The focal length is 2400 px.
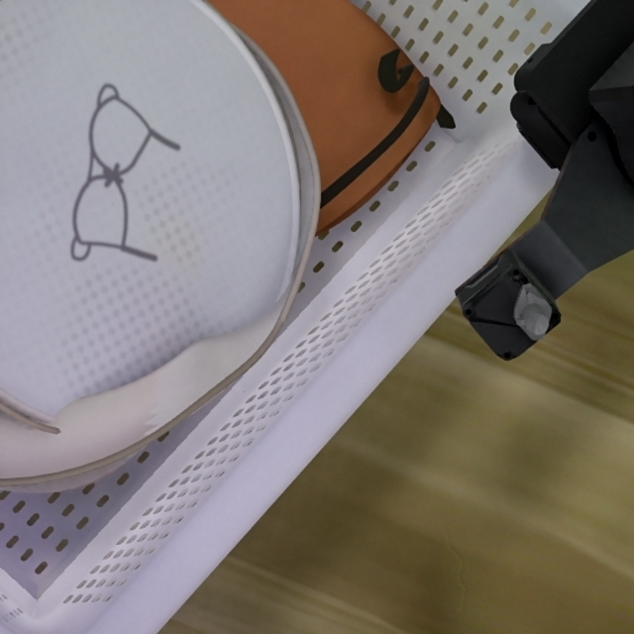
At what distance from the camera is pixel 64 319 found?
835 millimetres

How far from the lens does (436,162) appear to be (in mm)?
1002

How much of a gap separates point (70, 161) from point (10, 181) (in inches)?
0.94

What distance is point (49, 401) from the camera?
32.97 inches

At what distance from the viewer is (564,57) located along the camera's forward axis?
2.697 feet

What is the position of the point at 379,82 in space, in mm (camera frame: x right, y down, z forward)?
(25, -94, 965)

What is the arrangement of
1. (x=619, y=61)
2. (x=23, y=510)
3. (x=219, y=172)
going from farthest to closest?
(x=23, y=510)
(x=219, y=172)
(x=619, y=61)

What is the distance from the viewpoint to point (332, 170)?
0.972 meters

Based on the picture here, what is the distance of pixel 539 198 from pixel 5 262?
0.209 metres

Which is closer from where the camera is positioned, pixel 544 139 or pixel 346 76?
pixel 544 139

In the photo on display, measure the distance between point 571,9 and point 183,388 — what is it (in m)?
0.216

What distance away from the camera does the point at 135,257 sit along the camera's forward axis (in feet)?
2.779

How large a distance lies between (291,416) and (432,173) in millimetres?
174

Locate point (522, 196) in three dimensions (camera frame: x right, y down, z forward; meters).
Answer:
(0.077, -0.045, 0.900)

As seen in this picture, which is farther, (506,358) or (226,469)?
(226,469)

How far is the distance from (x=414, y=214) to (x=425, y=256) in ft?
0.317

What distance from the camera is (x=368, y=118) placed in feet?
3.211

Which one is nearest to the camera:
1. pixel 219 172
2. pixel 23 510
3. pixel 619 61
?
pixel 619 61

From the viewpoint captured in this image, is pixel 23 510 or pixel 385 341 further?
pixel 23 510

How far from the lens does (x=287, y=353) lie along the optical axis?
96.4cm

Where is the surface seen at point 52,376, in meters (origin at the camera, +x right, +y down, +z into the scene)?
(-0.092, 0.021, 0.836)

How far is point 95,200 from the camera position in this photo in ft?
2.740
